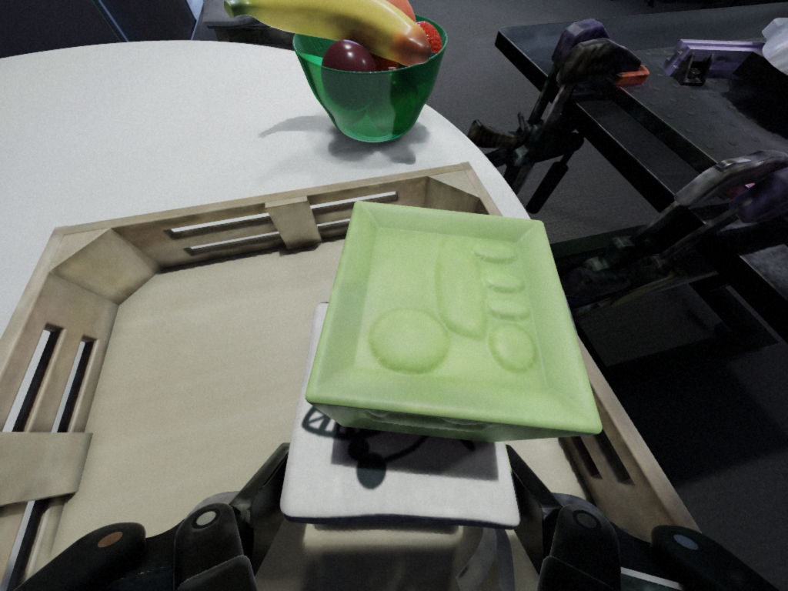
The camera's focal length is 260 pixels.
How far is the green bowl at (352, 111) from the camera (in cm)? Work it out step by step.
Physical size ≈ 12.5 cm
Opposite edges: (312, 92), (438, 71)
Size in pixels = √((438 − 312)² + (92 − 71)²) = 128 px
Distance = focal length × physical size / size in pixels = 260 × 12.5 / 128 = 25.4 cm
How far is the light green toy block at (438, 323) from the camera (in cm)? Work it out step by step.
Physical size ≈ 5.3 cm
Opposite edges: (326, 311), (576, 338)
Size in pixels = √((576 − 326)² + (338 − 311)²) = 251 px
Distance = focal length × physical size / size in pixels = 260 × 5.3 / 251 = 5.5 cm
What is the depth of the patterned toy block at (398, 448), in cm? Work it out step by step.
Physical size ≈ 7.9 cm
Opposite edges: (297, 407), (516, 496)
Size in pixels = √((516 − 297)² + (496 − 407)²) = 236 px
Distance = focal length × physical size / size in pixels = 260 × 7.9 / 236 = 8.7 cm
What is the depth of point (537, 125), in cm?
33.0
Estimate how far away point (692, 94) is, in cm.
27.9
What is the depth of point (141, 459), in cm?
15.1
